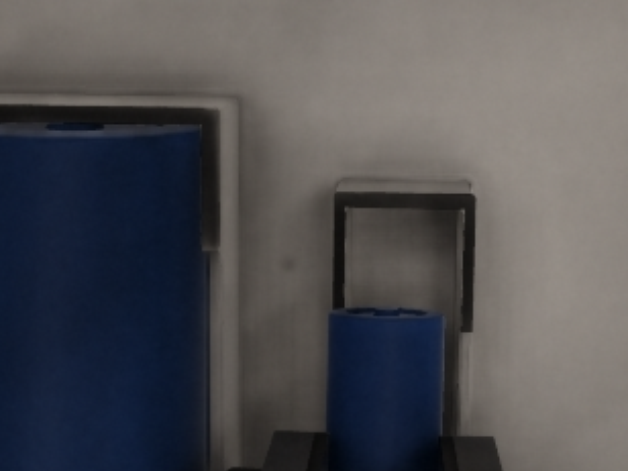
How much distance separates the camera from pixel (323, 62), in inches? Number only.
6.7
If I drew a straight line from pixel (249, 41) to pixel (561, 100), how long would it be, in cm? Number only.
4.3
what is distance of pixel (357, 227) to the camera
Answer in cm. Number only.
17.3
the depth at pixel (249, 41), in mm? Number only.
170
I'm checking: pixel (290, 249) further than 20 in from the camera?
No.
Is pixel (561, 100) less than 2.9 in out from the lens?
No.
